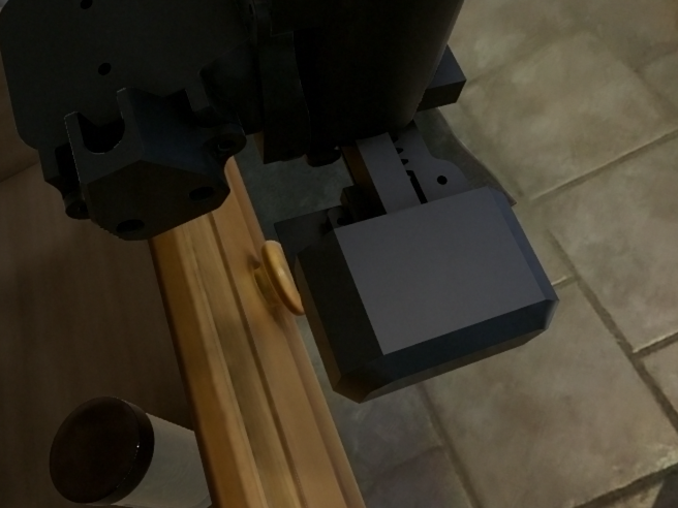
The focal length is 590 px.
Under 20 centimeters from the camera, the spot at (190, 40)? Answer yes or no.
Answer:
Yes
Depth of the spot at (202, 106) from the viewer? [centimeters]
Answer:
Approximately 12.5 centimeters
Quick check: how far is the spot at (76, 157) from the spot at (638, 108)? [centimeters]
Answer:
Approximately 116.0 centimeters
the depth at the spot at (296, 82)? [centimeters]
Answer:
Approximately 13.4 centimeters
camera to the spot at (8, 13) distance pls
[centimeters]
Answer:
Approximately 14.4 centimeters
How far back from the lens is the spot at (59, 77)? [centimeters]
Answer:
Approximately 13.5 centimeters
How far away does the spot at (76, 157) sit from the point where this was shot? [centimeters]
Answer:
Approximately 11.6 centimeters
